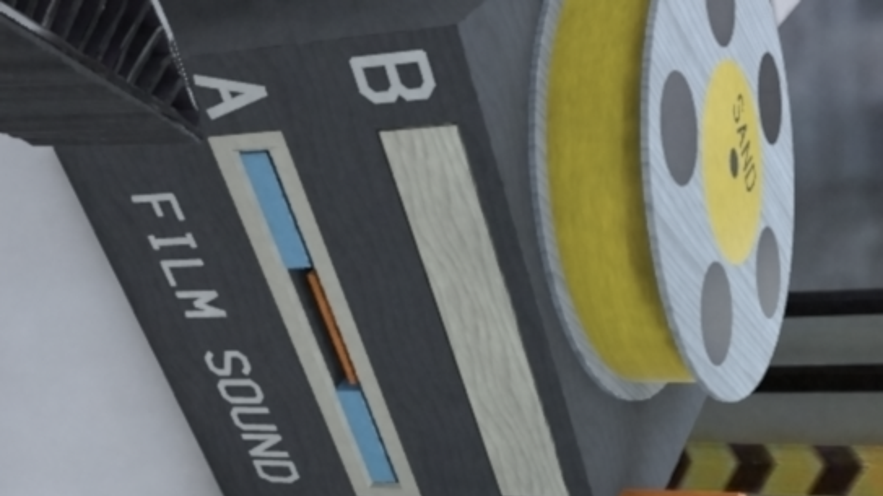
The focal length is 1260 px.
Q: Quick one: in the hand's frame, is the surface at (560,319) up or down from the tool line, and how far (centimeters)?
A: Shift 3.9 cm up.
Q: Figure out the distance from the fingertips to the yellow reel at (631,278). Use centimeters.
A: About 22.1 cm straight-line.
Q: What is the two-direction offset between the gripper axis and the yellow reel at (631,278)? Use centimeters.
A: Shift 5.2 cm right and 5.1 cm up.
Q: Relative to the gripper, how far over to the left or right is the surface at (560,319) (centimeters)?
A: Looks like 2.8 cm right.
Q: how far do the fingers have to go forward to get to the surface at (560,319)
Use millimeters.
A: Something like 217 mm.
